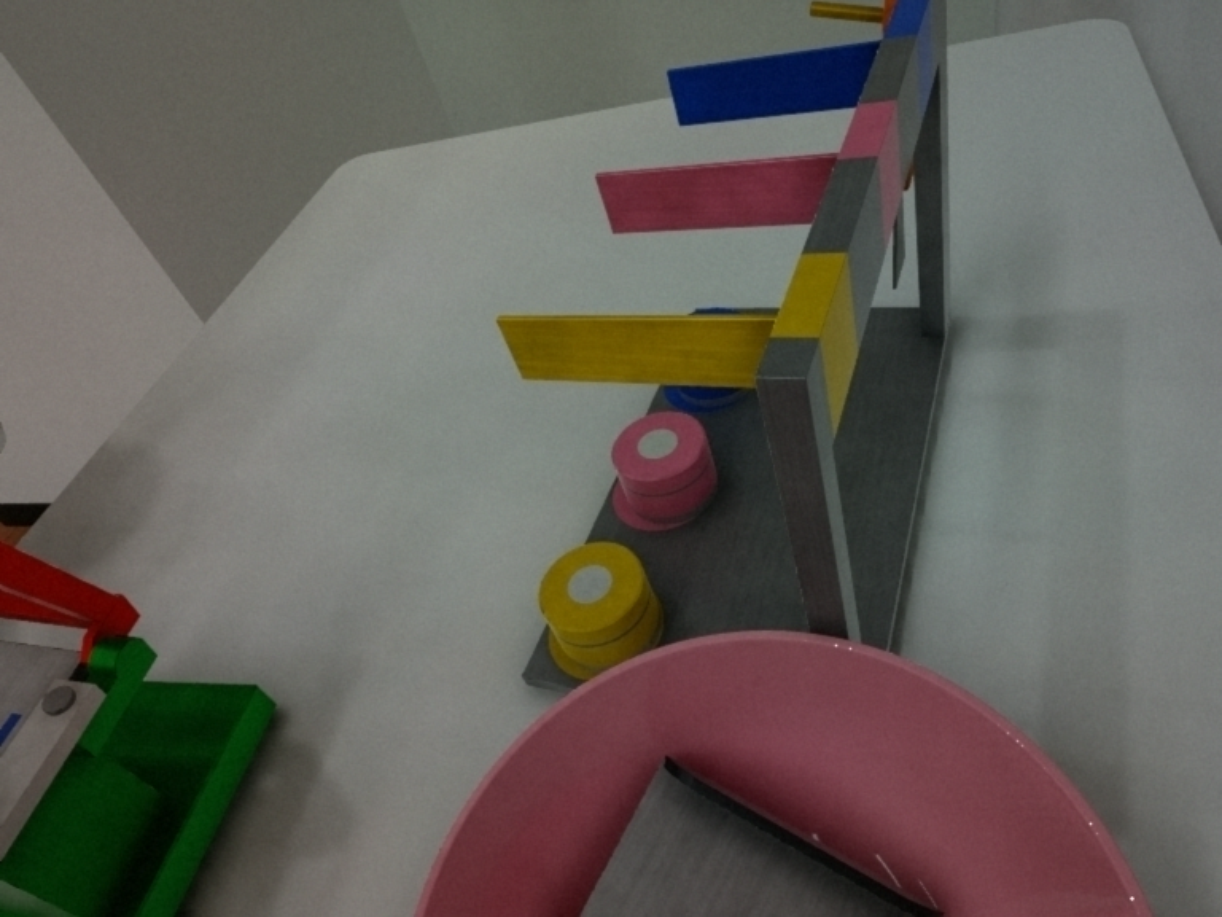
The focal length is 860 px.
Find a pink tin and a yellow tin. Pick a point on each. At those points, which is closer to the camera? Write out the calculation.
Pink tin: pixel (662, 457), depth ≈ 33.0 cm
Yellow tin: pixel (602, 608), depth ≈ 28.8 cm
Comparison: 28.8 < 33.0
Closer to the camera: yellow tin
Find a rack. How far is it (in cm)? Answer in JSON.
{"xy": [842, 537], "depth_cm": 19.9}
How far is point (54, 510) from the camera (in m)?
0.491
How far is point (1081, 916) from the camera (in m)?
0.178
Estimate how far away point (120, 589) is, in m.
0.424
